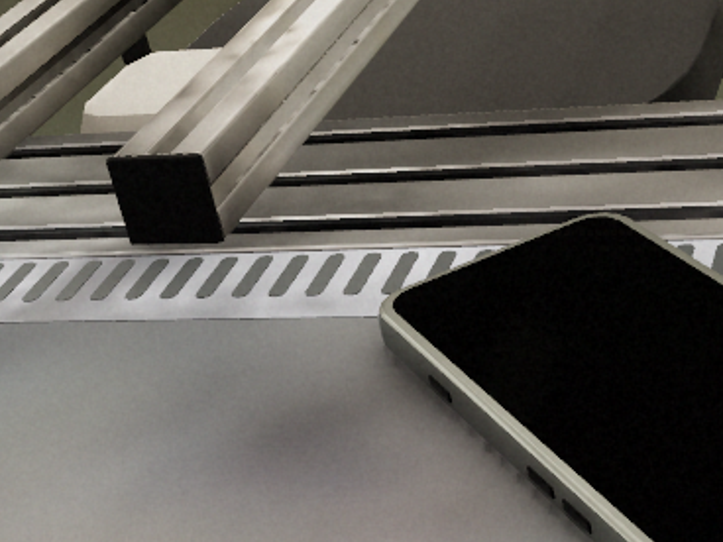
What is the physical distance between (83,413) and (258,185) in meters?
0.116

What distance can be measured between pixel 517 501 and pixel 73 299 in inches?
6.95

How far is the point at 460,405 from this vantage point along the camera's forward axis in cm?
39.3

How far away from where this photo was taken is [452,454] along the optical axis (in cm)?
38.8

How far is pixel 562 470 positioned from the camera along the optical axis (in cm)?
35.4

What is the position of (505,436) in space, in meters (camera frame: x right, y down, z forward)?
(0.031, 0.036, 0.373)

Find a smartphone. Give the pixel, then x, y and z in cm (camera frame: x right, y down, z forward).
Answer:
(710,486), at (6.9, 4.3, 33.9)

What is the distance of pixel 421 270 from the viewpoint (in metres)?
0.468

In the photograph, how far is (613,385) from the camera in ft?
1.239

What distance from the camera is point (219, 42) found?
153.8cm

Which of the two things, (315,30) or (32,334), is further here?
(315,30)

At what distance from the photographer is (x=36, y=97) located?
61.9 cm

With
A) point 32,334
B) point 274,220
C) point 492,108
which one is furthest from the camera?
point 492,108

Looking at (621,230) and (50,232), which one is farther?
(50,232)

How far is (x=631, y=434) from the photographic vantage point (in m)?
0.360

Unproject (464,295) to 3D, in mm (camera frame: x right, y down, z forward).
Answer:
(26, 6, 427)

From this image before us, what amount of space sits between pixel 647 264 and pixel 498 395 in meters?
0.063

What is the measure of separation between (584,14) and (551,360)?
1061mm
